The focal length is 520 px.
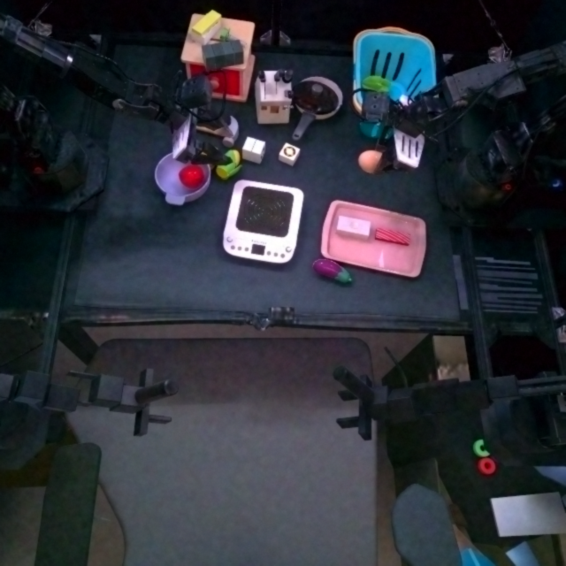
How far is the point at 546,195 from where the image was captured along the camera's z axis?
45.39 inches

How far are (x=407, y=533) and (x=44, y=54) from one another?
1112 millimetres

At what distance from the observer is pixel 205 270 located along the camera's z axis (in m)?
1.10

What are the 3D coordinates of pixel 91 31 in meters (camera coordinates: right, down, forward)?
(-0.484, -0.636, 1.324)

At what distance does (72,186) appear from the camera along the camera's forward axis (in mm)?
1101

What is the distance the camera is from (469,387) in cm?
74.3

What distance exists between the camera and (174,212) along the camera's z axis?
3.786 feet

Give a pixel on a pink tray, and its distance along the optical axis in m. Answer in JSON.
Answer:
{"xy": [337, 249], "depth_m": 1.142}

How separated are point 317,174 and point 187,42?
42.4 centimetres

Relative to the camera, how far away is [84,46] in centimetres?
87.1

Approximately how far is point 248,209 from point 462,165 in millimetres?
472

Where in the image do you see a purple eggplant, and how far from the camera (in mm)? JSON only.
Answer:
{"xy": [328, 268], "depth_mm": 1091}

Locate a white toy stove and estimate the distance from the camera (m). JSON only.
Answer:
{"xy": [257, 204], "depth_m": 1.137}

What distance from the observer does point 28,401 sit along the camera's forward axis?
0.72m

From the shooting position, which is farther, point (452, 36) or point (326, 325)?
point (452, 36)

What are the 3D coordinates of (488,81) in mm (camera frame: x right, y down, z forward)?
(329, -322, 838)

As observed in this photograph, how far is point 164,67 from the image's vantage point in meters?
1.32

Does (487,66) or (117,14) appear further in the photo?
(117,14)

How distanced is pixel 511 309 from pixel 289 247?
0.49 meters

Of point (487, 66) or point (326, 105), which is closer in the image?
point (487, 66)
